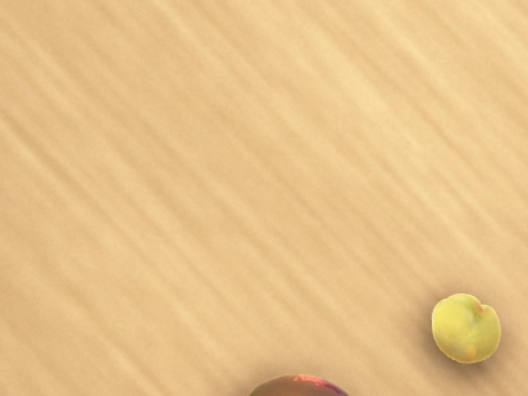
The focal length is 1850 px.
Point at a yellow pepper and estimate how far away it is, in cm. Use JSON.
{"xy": [453, 326], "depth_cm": 69.7}
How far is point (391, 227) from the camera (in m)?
0.737
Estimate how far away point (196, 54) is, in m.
0.746
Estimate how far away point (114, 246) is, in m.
0.698
